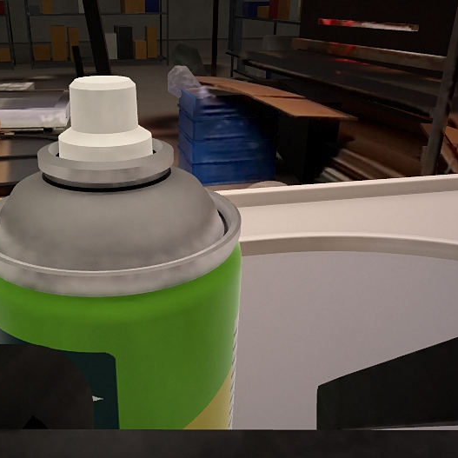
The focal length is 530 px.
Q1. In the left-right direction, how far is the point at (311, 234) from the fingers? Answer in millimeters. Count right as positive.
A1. +137

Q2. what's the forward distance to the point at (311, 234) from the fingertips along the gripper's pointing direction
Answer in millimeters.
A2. 351

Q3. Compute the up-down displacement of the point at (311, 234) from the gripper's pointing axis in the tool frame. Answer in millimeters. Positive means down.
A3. -47

